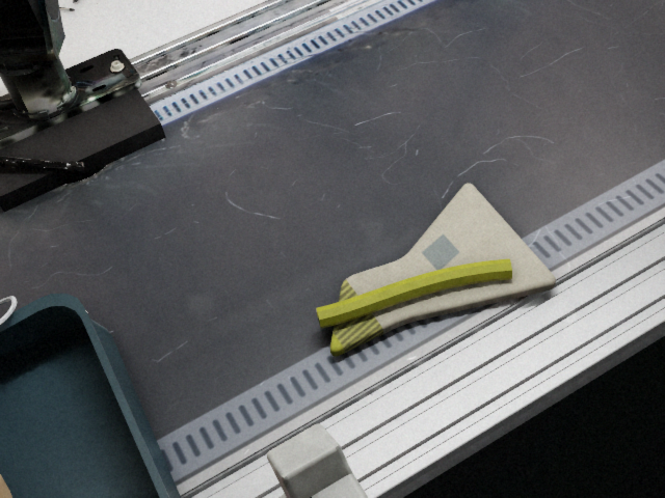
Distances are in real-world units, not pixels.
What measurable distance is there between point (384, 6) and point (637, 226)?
415mm

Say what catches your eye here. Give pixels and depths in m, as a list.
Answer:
- curved yellow bar (475, 275): 0.720 m

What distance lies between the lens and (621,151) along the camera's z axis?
32.35 inches

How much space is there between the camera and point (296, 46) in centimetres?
97.5

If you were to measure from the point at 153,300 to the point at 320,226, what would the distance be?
16.8 cm

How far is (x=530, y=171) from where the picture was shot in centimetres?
81.8

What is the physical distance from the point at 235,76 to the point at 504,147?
1.031ft

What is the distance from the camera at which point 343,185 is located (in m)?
0.833

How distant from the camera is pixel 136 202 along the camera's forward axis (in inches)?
33.38

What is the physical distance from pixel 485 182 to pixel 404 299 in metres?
0.169

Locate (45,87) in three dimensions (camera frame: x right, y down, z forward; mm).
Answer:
(-294, -165, 873)

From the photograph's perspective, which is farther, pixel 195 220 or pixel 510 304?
pixel 195 220

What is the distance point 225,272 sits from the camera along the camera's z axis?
0.781m

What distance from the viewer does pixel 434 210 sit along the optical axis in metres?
0.801

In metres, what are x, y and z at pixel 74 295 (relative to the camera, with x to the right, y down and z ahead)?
(-0.237, 0.042, 0.783)

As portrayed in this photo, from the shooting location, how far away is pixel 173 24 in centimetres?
103.0

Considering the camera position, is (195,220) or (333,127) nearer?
(195,220)

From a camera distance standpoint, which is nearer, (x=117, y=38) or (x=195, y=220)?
(x=195, y=220)
